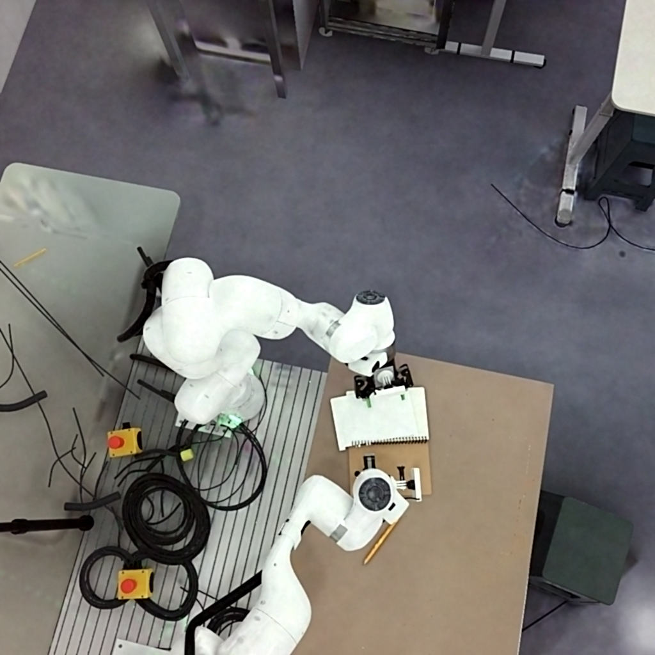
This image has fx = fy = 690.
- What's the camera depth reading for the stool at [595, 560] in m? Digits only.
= 2.12
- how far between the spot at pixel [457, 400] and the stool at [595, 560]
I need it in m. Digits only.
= 0.77
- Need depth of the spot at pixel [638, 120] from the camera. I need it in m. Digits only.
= 2.50
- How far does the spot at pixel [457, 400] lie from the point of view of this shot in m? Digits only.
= 1.83
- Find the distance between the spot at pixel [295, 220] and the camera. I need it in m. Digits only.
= 2.95
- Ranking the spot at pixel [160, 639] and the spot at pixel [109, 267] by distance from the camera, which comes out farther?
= spot at pixel [109, 267]
